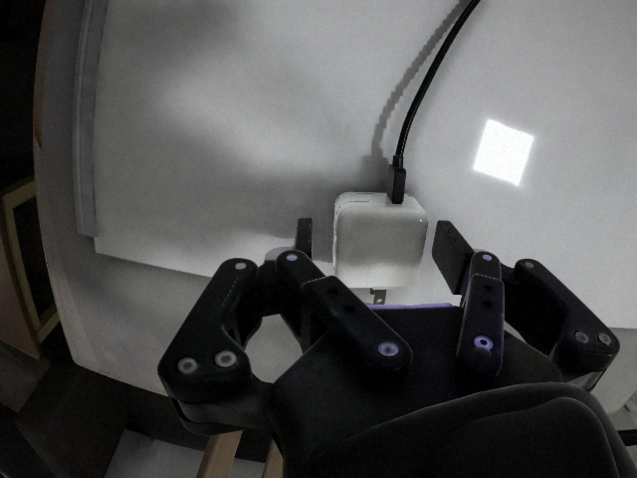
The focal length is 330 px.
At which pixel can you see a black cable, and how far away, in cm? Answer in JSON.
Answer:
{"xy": [428, 81], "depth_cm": 13.6}

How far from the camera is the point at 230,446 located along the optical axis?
0.322m

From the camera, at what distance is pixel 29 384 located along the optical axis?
0.828 m

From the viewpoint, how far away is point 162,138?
158 millimetres

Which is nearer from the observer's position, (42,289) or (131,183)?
(131,183)

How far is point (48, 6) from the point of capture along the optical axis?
0.123 metres

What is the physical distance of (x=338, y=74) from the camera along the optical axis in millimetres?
146

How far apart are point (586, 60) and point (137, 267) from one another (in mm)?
323

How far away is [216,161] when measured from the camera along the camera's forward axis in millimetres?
164

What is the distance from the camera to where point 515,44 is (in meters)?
0.135

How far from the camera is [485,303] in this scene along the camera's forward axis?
0.292ft

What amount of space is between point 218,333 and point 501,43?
187 mm

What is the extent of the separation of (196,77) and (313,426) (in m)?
0.158

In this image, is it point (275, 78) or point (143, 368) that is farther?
point (143, 368)

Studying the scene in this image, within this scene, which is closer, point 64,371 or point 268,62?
point 268,62

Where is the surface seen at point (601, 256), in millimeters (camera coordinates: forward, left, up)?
(193, -222, -14)

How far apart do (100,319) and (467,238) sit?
28.1 cm

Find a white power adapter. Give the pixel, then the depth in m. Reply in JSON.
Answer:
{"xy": [393, 238], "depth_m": 0.154}

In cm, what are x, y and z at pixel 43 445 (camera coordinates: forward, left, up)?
(67.4, 91.8, -68.9)
